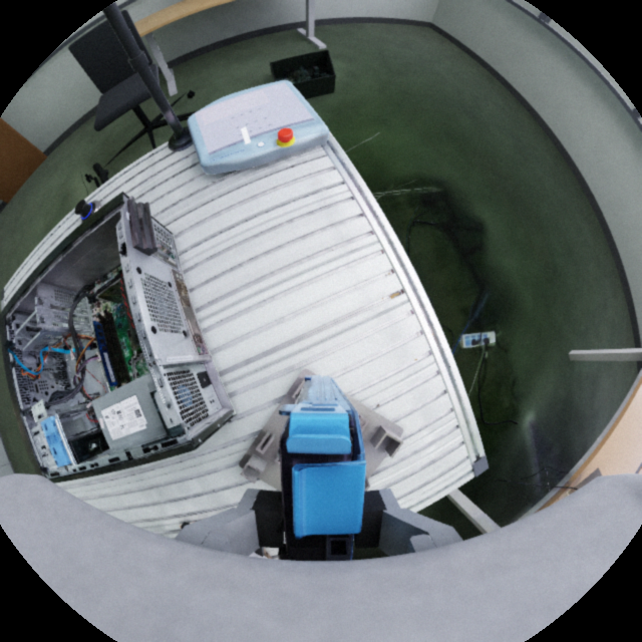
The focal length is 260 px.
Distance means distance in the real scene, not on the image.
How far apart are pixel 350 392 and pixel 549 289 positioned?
1771 mm

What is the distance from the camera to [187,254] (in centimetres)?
43.9

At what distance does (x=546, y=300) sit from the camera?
1.29m

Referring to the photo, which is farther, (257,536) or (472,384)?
(472,384)

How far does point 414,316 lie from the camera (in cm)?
44.0

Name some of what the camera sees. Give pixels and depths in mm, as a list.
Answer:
- memory module (109, 375): 374 mm
- robot teach pendant (218, 144): 414 mm
- blue black computer component (320, 496): 63 mm

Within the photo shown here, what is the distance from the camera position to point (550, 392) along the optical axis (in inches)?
48.66

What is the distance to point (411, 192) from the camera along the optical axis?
52.10 inches

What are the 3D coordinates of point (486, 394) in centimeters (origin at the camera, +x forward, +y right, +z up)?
(122.5, 92.3, -41.2)

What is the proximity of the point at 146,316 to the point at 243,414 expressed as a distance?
0.25 meters

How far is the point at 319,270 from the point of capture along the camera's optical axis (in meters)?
0.44

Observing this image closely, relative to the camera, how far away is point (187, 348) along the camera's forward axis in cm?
34.0

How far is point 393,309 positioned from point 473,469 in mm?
375

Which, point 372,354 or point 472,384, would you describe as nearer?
point 372,354

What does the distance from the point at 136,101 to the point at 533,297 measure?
266.7cm

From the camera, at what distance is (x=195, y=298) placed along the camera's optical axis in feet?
1.42

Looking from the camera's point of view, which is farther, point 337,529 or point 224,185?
point 224,185

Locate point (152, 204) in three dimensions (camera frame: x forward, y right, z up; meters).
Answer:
(0.448, -0.365, 0.254)
